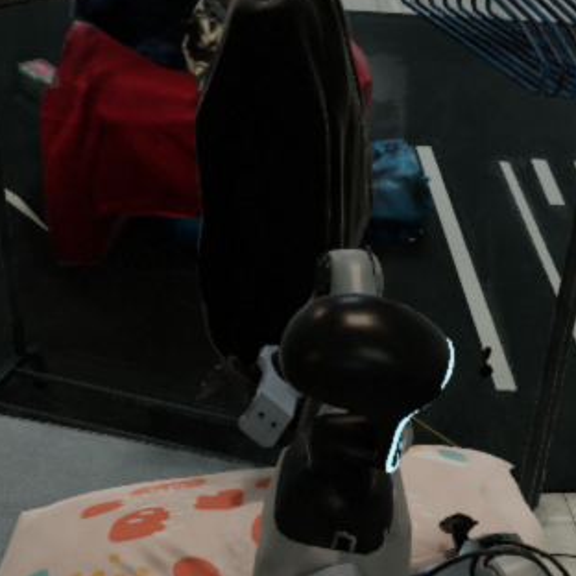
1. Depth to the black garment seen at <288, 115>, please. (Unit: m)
The camera is 1.7m from the black garment seen at <288, 115>.
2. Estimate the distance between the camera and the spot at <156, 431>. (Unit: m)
Roughly 2.7m.
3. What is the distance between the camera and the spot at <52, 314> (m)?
Approximately 3.1m.
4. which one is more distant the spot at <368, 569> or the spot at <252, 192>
I'd go with the spot at <252, 192>.
